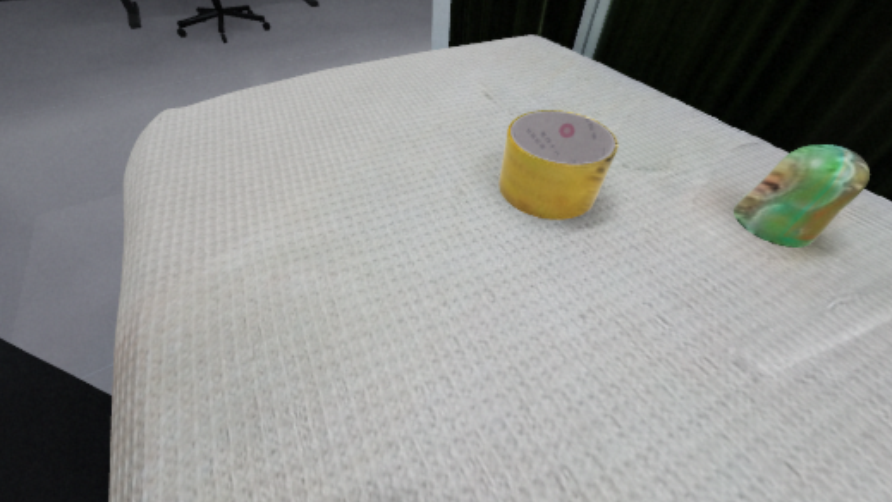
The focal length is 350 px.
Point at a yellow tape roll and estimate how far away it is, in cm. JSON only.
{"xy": [571, 153], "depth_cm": 32.2}
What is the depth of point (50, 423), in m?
0.278
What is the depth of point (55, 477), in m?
0.267
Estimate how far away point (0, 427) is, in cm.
24.1
